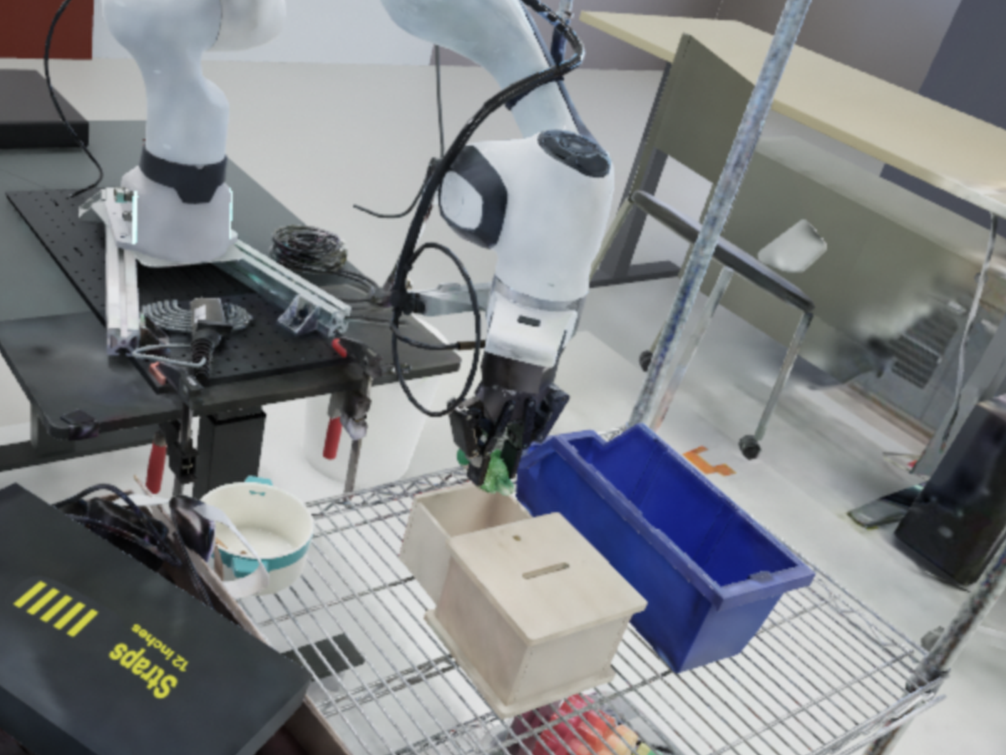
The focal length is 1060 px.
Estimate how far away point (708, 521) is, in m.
1.202
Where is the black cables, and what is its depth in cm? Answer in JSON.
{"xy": [139, 513], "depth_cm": 83.3}
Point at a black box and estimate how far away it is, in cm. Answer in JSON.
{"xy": [134, 673], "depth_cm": 65.2}
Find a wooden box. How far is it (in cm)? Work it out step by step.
Location: (569, 613)
Edges: (441, 489), (594, 687)
Size in pixels = √((594 − 441)² + (687 − 489)²) = 250 px
True size ≈ 26.0 cm
Depth = focal length × true size / size in pixels = 1060 × 26.0 / 250 = 110.2 cm
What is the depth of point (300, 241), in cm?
165.7
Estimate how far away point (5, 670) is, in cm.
62.0
